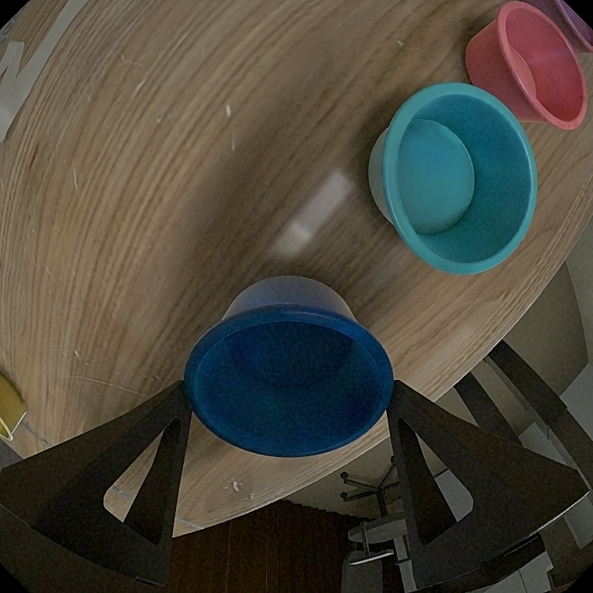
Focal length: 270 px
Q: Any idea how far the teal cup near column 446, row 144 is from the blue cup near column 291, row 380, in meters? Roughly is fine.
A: roughly 0.15 meters
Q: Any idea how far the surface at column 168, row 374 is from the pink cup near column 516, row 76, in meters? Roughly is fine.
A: roughly 0.25 meters
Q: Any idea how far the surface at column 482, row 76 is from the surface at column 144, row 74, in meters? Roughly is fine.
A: roughly 0.17 meters
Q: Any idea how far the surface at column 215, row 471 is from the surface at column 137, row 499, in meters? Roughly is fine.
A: roughly 0.18 meters
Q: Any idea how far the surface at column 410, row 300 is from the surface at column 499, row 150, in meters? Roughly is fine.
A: roughly 0.09 meters
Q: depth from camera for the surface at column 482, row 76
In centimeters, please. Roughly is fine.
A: roughly 8 centimeters
